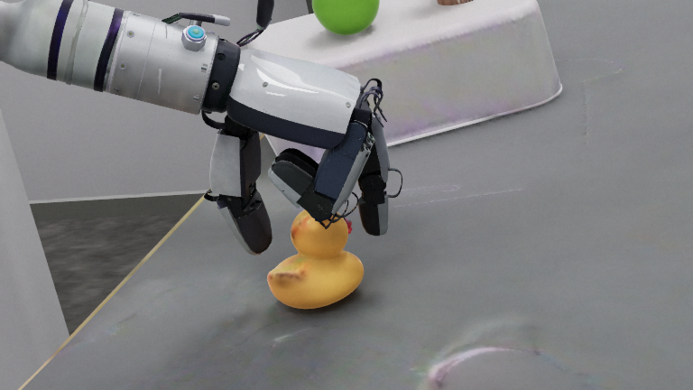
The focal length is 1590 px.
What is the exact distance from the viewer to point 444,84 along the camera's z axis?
1.454 metres

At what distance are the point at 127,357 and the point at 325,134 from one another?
9.34 inches

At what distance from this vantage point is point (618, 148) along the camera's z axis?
133.7 cm

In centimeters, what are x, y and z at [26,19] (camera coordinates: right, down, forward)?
(-21.3, -11.7, 106.0)

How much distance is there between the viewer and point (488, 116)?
4.811ft

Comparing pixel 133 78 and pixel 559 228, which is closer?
pixel 133 78

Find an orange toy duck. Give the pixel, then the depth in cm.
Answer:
(316,283), 114.5 cm

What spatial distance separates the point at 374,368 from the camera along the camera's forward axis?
1.064 m

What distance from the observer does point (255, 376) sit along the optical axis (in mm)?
1089

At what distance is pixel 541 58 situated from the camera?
4.828 feet

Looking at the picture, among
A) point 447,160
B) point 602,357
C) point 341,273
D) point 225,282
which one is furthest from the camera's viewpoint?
point 447,160

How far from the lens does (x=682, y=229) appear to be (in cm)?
116.3

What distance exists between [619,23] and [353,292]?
60.9 cm

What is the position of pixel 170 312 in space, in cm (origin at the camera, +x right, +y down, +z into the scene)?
(-13.4, 9.0, 121.8)

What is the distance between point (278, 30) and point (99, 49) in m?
0.523

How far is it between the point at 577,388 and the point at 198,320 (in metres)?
0.332

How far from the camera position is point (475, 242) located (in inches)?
48.04

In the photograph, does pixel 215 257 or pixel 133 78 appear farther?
pixel 215 257
